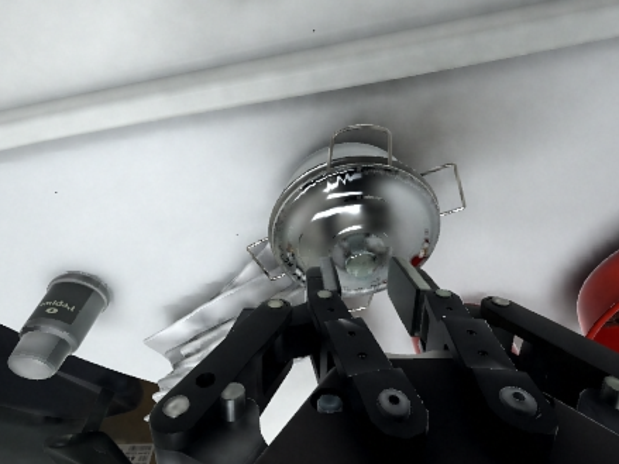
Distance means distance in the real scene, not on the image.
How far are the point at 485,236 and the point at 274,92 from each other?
0.631 ft

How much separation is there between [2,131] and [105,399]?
708 millimetres

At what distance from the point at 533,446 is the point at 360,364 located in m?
0.036

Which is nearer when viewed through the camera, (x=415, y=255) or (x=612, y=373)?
(x=612, y=373)

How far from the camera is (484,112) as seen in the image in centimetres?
19.6

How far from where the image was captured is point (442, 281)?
28.3 centimetres

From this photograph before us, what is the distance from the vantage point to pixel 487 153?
0.213 m

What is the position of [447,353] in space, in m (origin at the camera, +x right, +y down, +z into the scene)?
(0.040, 0.035, 0.099)

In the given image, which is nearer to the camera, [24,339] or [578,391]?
[578,391]

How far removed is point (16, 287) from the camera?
10.53 inches

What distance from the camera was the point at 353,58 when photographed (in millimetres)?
150

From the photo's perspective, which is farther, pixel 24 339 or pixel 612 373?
pixel 24 339

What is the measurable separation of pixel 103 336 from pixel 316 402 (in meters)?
0.303

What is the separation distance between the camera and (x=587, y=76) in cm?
18.7

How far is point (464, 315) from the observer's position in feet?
0.374

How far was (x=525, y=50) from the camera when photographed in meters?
0.150

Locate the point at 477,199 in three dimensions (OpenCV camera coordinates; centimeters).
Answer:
(11.6, -2.3, 23.4)
